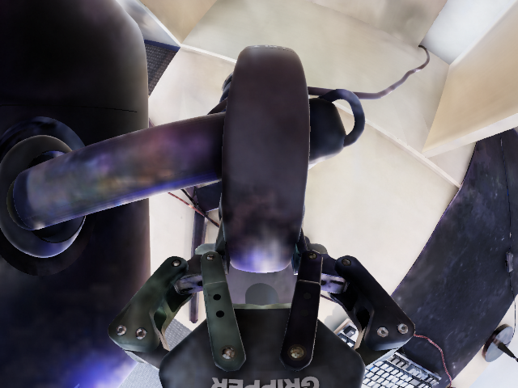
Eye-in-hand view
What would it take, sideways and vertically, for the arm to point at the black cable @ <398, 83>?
right 0.152 meters, up 0.109 meters
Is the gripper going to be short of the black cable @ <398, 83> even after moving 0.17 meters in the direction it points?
no
